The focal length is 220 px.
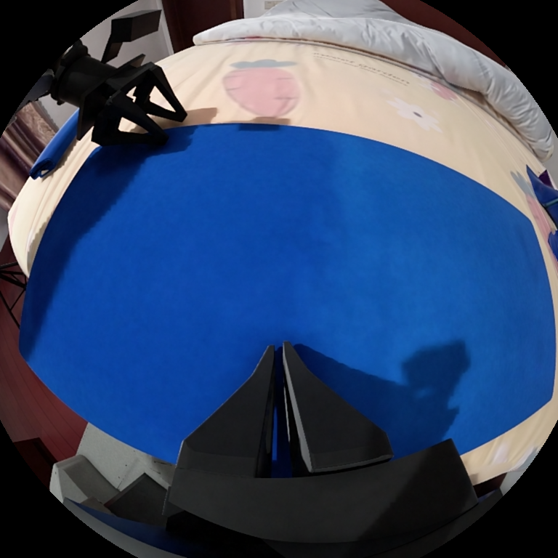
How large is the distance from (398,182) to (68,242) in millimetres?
317

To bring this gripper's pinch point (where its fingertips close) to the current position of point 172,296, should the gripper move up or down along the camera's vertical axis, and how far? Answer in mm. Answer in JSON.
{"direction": "up", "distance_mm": 28}

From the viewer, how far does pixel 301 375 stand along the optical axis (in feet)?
0.230

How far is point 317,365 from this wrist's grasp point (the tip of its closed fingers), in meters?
0.024

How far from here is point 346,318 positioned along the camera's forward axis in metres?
0.121

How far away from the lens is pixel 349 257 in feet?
0.438

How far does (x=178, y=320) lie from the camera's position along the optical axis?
0.391 feet

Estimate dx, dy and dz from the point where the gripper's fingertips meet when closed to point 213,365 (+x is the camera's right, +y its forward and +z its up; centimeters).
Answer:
(-3.7, 0.0, -1.0)

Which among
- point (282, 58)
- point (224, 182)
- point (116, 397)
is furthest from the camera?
point (282, 58)

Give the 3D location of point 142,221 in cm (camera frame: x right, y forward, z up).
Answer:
(-10.7, 14.1, 4.5)

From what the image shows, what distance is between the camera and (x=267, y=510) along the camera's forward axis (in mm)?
25

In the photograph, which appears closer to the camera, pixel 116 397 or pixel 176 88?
pixel 116 397

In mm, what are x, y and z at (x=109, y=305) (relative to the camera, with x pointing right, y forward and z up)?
(-122, 120, -19)

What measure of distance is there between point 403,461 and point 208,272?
13.0 centimetres

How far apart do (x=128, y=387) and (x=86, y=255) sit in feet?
0.384

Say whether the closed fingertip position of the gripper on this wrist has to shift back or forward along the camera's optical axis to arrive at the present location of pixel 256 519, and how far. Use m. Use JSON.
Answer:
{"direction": "back", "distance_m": 0.088}

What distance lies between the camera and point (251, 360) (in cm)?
11.3

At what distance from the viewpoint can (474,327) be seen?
0.118 m

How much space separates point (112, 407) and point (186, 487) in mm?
127

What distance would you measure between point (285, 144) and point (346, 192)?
2.91 inches

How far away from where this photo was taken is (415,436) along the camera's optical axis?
96 millimetres

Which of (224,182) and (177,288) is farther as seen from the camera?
(224,182)

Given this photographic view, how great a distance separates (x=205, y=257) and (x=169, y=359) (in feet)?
0.222

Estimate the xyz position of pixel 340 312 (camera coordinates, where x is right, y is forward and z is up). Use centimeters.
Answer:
(3.6, 12.2, -2.0)

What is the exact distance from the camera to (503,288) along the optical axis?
0.423 ft

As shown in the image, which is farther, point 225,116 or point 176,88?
point 176,88

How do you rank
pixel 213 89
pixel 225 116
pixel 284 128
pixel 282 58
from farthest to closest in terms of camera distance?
pixel 282 58
pixel 213 89
pixel 225 116
pixel 284 128
